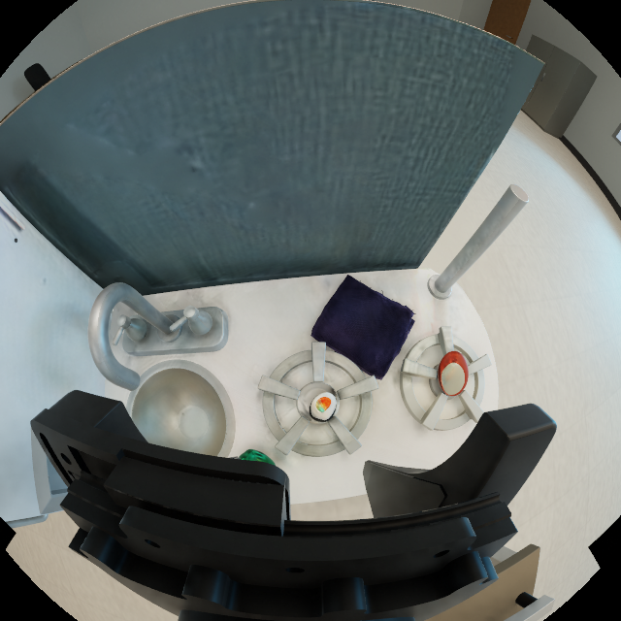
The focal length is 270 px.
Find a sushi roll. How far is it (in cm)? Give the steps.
Location: (327, 406)
Opposite edges: (309, 407), (336, 407)
Apparent span = 336 - 309 = 27 px
True span ≈ 2.8 cm
Distance from the camera = focal length * true span / apparent span = 270 * 2.8 / 27 = 28.0 cm
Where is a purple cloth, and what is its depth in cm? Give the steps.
Location: (377, 334)
Opposite edges: (327, 302), (400, 348)
Apparent span = sqrt((400 - 327)^2 + (348 - 302)^2) = 86 px
True span ≈ 11.3 cm
Distance from the camera = focal length * true span / apparent span = 270 * 11.3 / 86 = 35.5 cm
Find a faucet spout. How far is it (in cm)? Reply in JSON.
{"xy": [112, 293], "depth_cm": 19.0}
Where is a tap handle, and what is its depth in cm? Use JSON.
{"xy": [196, 319], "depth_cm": 29.4}
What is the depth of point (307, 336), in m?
0.34
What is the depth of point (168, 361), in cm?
31.9
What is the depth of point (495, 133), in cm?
15.7
